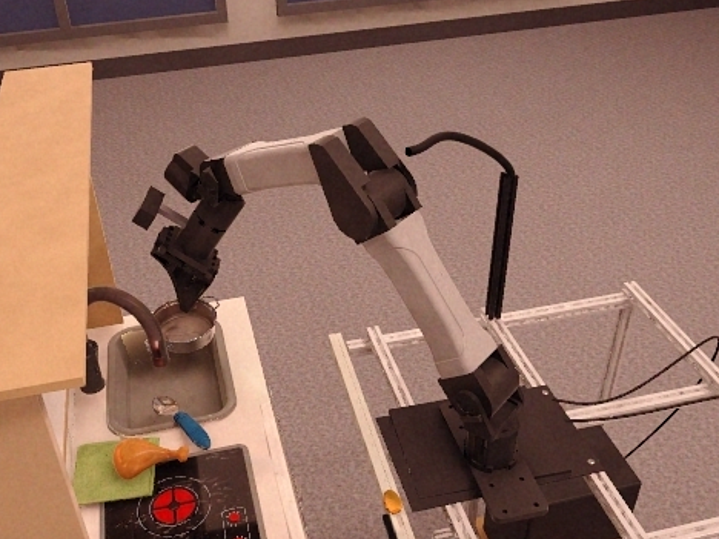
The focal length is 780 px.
For this image, determine the depth of the spot at [129, 191]. [cm] A rough figure will do.

293 cm.

For this image, determine the depth of the spot at [172, 444]. [cm] A rough figure will do.

105 cm.

For this image, determine the depth of the tap spout at [139, 310]. [cm] A rough figure will do.

103 cm.

For this image, determine the depth of the blue handled spoon at [160, 404]. [cm] A rough figure will do.

112 cm.

